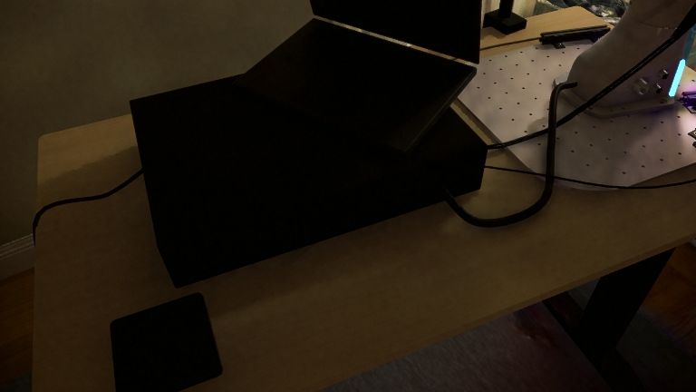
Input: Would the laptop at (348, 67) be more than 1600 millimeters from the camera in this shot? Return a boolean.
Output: false
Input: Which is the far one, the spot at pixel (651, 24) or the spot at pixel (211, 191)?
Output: Between the spot at pixel (651, 24) and the spot at pixel (211, 191), the more distant from the lens is the spot at pixel (651, 24).
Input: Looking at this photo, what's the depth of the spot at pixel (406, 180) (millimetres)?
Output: The spot at pixel (406, 180) is at a depth of 757 millimeters.
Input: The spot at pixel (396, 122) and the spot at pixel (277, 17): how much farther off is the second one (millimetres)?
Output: From the viewpoint, the spot at pixel (277, 17) is farther than the spot at pixel (396, 122) by approximately 1006 millimeters.
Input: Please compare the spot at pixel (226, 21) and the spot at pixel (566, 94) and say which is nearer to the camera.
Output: Between the spot at pixel (226, 21) and the spot at pixel (566, 94), the lens is nearest to the spot at pixel (566, 94).
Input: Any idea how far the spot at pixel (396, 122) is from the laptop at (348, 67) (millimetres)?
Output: The distance of the spot at pixel (396, 122) from the laptop at (348, 67) is about 161 millimeters.
